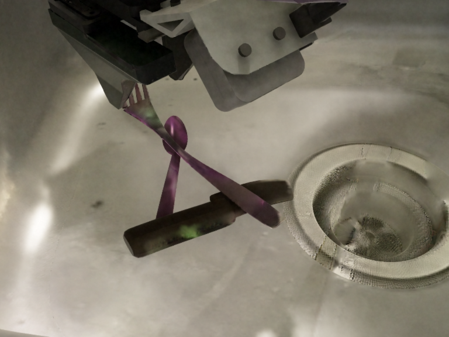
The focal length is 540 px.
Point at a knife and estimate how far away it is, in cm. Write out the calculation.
Pixel: (161, 231)
Opposite edges: (128, 248), (235, 204)
Size in pixels = √((235 - 128)² + (248 - 204)²) = 116 px
Physical size ≈ 7.3 cm
Depth = focal length × physical size / size in pixels = 540 × 7.3 / 116 = 34.0 cm
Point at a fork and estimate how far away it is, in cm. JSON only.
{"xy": [255, 202], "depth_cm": 33.8}
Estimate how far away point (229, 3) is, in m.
0.23
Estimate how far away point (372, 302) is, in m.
0.31
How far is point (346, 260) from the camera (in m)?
0.33
